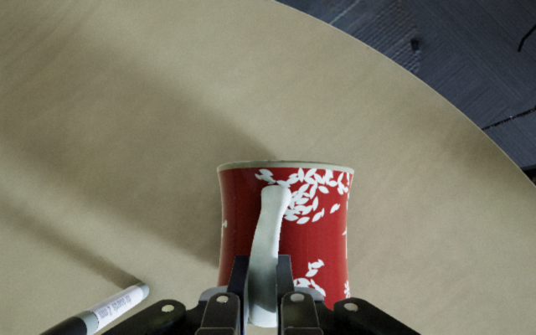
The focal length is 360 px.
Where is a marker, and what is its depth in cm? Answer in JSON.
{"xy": [96, 320], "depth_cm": 20.1}
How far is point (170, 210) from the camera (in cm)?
29.6
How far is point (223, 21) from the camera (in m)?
0.317
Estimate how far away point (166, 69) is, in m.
0.312
